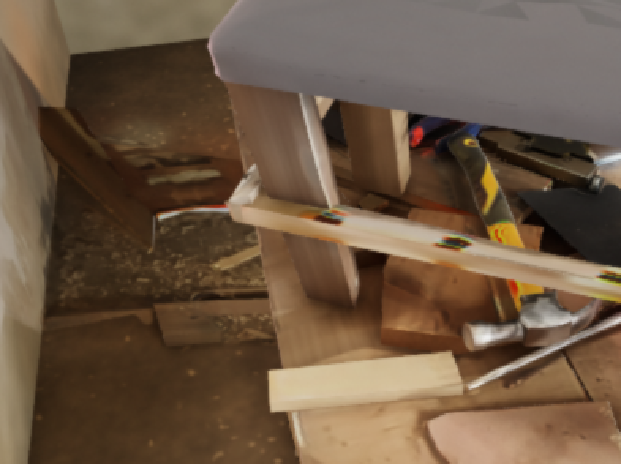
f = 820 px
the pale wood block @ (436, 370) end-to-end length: 148 millimetres
